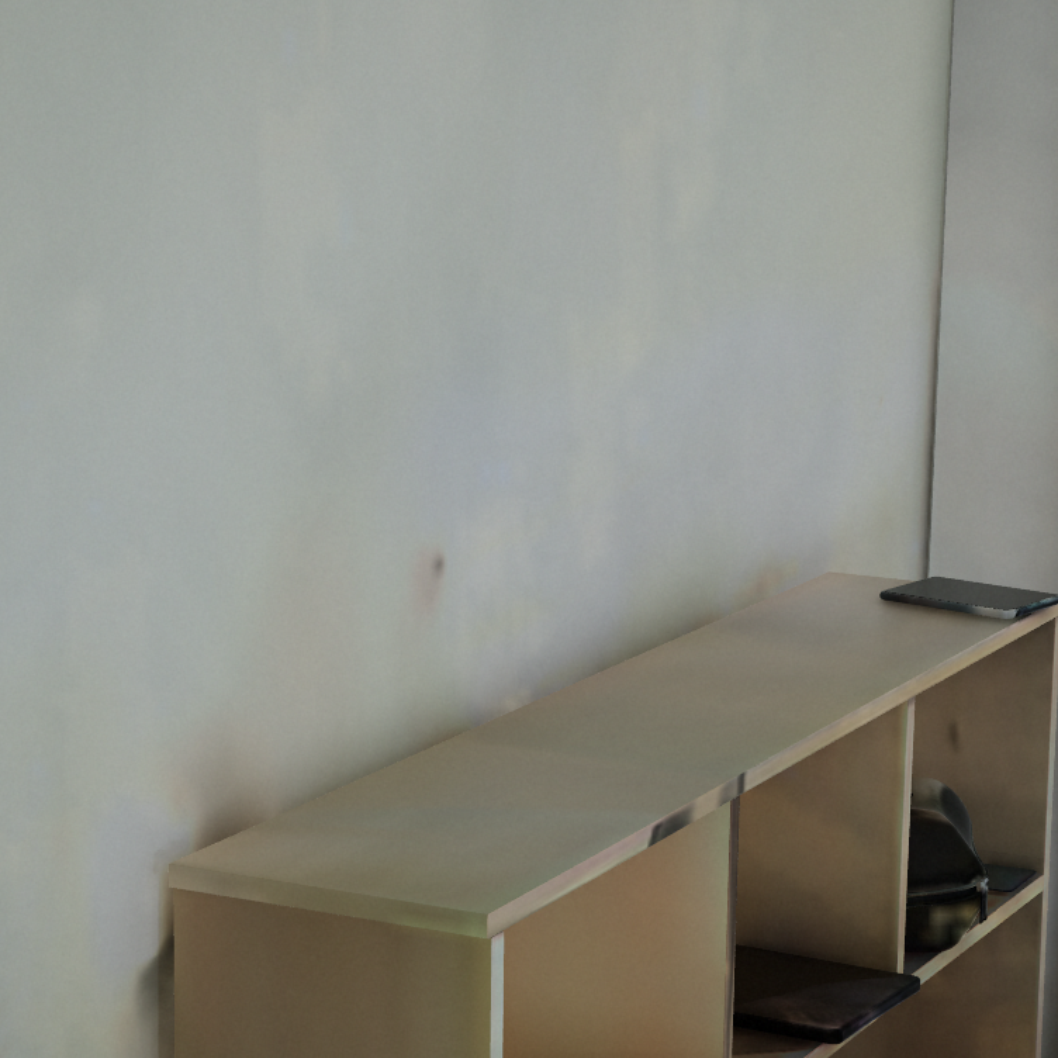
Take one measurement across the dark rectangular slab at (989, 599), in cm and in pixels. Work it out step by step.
Actual size ≈ 15.0 cm
Edge pixels: (896, 586), (1045, 608)
Apparent size = √((1045 − 896)² + (608 − 586)²) = 151 px
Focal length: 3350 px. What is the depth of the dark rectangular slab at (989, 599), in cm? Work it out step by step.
Depth = focal length × actual size / apparent size = 3350 × 15.0 / 151 = 332.8 cm
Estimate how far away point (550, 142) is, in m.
2.794
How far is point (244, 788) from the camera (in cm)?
243.7
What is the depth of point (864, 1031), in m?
3.433
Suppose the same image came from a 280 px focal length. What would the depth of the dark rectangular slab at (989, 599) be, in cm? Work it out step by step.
Depth = focal length × actual size / apparent size = 280 × 15.0 / 151 = 27.8 cm
